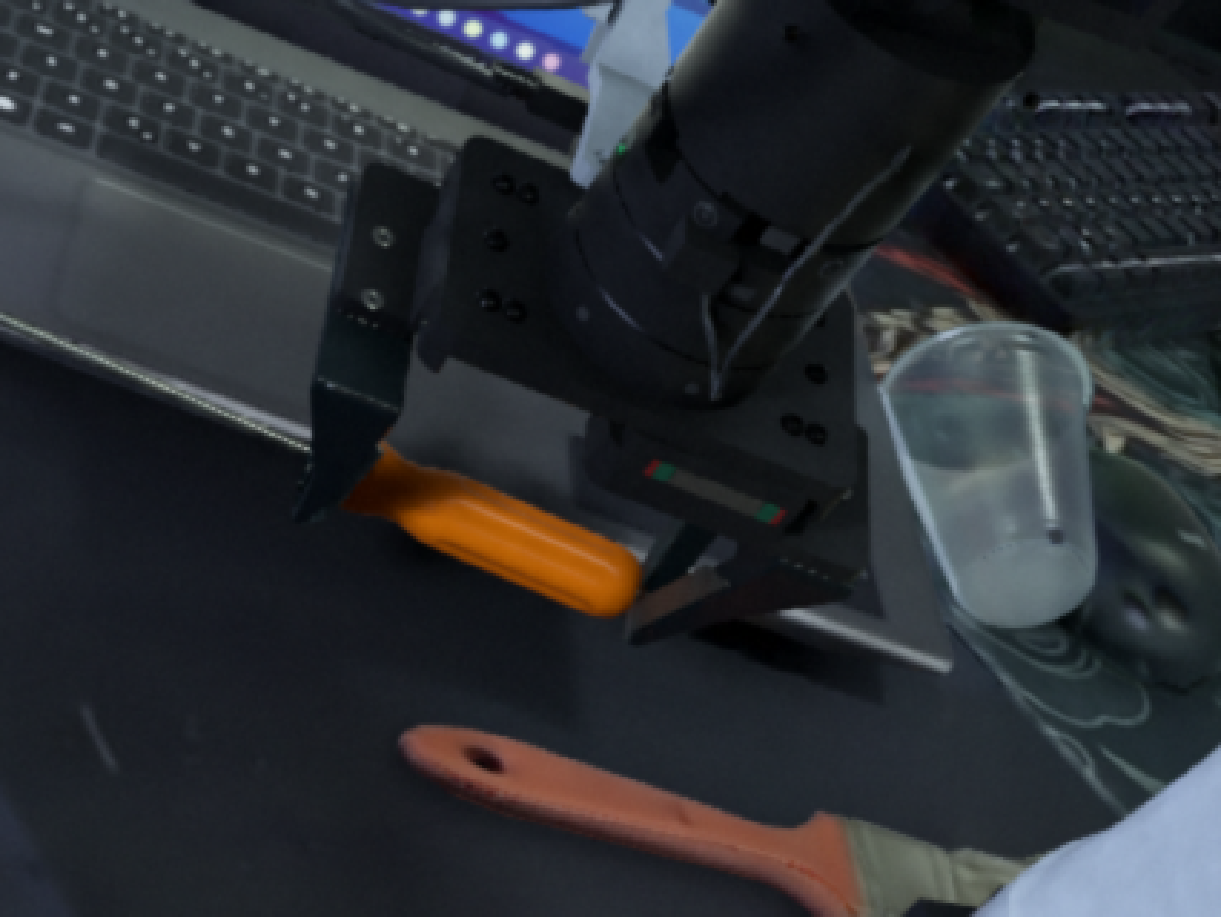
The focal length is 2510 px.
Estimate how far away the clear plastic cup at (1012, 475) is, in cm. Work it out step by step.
True span: about 10.1 cm
Endpoints: (970, 324), (1052, 618)
Span in pixels = sqrt((1052 - 970)^2 + (618 - 324)^2) = 305 px
Distance from the camera = focal length * true span / span in pixels = 2510 * 10.1 / 305 = 83.1 cm
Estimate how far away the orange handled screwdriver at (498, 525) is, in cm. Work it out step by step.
True span: about 1.9 cm
Endpoints: (481, 566), (511, 495)
Span in pixels = sqrt((511 - 481)^2 + (566 - 495)^2) = 77 px
Distance from the camera = focal length * true span / span in pixels = 2510 * 1.9 / 77 = 61.9 cm
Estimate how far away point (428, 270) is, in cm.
55.1
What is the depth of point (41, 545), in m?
0.613
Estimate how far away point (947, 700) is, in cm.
75.2
